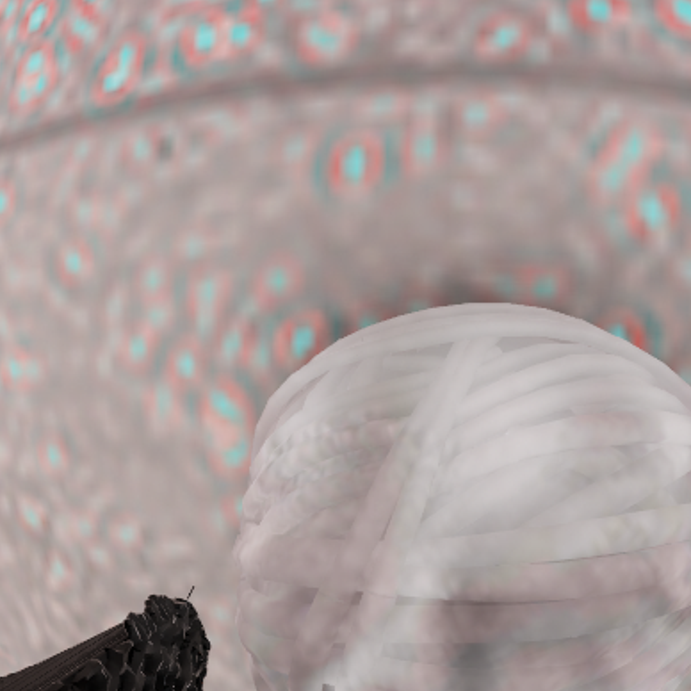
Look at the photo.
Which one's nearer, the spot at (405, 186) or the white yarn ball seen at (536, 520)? the white yarn ball seen at (536, 520)
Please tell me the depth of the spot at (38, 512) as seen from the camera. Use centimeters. around 15.3 cm
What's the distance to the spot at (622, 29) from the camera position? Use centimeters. around 10.7 cm
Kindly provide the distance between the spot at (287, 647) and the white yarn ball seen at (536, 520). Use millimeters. around 30 mm
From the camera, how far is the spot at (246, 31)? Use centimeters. around 12.5 cm
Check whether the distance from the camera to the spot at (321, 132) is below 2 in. no
